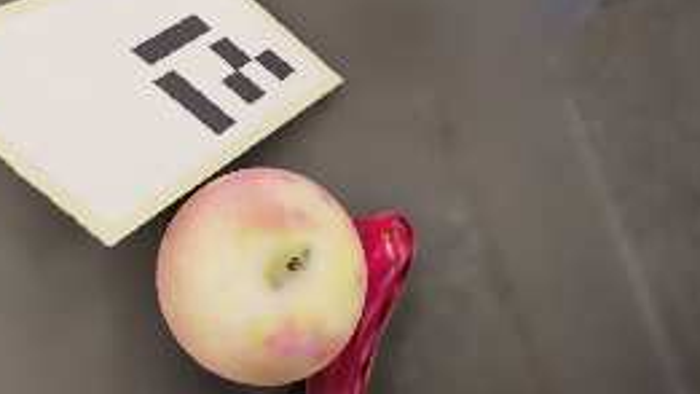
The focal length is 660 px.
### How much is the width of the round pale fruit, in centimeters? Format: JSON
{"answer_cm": 7.8}

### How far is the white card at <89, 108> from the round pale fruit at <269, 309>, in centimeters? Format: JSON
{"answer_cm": 9.9}

